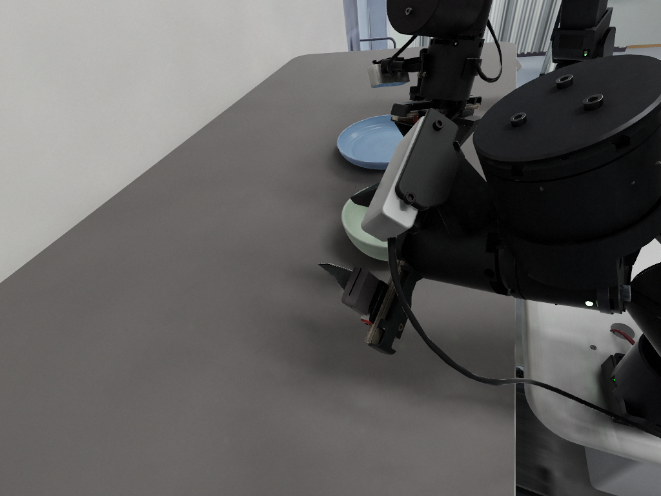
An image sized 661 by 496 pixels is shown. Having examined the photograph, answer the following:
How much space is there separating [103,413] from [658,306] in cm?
46.8

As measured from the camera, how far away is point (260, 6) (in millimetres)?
1042

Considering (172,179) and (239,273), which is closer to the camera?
(239,273)

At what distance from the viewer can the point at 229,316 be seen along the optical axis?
41.3cm

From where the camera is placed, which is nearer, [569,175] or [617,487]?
[569,175]

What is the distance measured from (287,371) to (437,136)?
28.3 centimetres

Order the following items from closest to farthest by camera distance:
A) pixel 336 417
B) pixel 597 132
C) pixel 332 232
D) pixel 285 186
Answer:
pixel 597 132 → pixel 336 417 → pixel 332 232 → pixel 285 186

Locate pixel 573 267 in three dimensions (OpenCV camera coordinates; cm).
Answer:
(10.2, 0.8, 13.6)

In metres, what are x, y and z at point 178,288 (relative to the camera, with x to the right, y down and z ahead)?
(-0.217, 0.058, 0.462)

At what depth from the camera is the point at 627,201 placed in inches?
4.46

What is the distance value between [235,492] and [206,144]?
732mm

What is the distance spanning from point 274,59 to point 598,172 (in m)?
1.268

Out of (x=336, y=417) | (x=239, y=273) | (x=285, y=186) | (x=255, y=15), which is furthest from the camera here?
(x=255, y=15)

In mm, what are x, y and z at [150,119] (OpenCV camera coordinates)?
(-413, -296, 744)

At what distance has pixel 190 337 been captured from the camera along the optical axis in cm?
39.9

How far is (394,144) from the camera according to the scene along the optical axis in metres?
0.652

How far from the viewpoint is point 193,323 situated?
0.414 m

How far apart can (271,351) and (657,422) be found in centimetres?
33.9

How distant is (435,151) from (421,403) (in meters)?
0.244

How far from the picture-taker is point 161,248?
533 millimetres

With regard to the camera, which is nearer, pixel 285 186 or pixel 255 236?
pixel 255 236

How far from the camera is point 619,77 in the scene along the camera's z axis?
0.113 meters

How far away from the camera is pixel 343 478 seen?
27.4 centimetres
